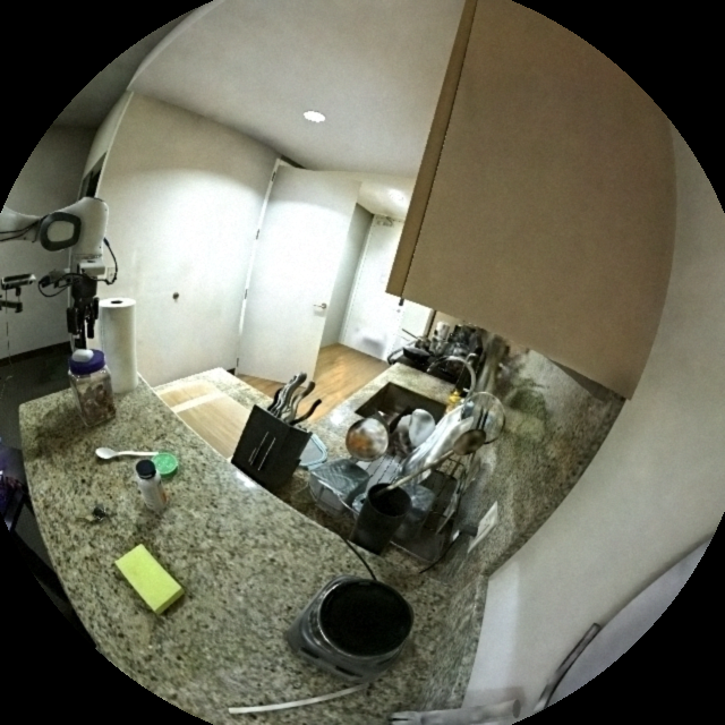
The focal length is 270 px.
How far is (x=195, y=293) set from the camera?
2013 millimetres

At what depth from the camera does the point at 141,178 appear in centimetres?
109.7

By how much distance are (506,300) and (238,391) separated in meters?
1.08

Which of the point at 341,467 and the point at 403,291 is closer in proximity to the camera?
the point at 403,291

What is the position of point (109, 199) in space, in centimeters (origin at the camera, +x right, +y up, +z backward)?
(-166.1, 106.6, -96.9)

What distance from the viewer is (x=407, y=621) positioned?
0.768ft

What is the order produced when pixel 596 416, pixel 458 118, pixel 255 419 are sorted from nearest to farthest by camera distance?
pixel 458 118, pixel 596 416, pixel 255 419

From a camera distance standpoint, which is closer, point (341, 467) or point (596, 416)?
point (596, 416)

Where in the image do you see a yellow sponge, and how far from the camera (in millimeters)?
(158, 586), 224 millimeters

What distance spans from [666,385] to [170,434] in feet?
3.02

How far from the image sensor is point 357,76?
80.1 centimetres

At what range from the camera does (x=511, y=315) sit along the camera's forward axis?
0.24 meters

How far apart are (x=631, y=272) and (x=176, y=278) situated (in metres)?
2.49

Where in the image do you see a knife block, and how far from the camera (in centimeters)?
(281, 462), 63.3 centimeters

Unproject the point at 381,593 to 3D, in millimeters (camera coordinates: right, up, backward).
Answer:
(26, -321, -279)

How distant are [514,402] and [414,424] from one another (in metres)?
0.32

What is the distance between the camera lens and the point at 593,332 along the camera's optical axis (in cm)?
20.7

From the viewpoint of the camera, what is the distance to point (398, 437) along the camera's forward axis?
36.16 inches

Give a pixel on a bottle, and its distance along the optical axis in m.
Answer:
(158,492), 0.358 m

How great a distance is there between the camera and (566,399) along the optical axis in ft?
1.13

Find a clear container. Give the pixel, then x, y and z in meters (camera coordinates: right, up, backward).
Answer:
(92, 403), at (-0.695, -0.106, -0.439)
